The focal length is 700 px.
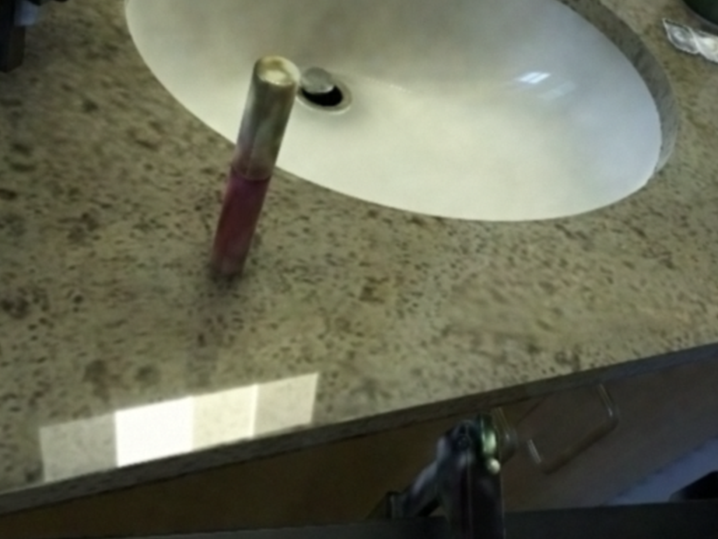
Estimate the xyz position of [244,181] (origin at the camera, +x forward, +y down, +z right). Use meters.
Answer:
(0.277, -0.035, -0.046)

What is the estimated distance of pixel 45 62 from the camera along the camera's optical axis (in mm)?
376

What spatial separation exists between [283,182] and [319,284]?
0.067m

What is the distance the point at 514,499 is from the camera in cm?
75.3

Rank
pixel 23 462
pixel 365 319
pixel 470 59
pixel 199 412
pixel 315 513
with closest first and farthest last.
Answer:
pixel 23 462, pixel 199 412, pixel 365 319, pixel 315 513, pixel 470 59

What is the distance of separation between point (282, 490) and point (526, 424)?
18.3 cm

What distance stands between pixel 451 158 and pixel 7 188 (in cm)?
43.8

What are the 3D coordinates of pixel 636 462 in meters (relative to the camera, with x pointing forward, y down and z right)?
(0.823, 0.222, 0.318)

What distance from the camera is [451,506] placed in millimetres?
266

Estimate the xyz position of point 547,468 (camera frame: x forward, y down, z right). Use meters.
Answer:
(0.528, 0.147, 0.140)

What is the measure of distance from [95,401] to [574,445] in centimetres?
34.8

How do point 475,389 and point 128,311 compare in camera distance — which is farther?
point 475,389

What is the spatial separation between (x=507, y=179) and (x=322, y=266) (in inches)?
13.74

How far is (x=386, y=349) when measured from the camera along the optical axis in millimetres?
332

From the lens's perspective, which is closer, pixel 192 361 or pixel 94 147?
pixel 192 361

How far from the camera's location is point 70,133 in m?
0.351

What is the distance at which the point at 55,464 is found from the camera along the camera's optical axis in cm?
25.6

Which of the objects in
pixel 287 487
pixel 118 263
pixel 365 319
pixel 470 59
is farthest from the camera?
pixel 470 59

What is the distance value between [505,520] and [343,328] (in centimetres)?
10.9

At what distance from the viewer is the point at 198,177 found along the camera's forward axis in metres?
0.360

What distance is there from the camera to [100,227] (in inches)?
12.72

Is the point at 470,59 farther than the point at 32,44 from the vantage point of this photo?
Yes

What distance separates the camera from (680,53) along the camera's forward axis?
1.987ft
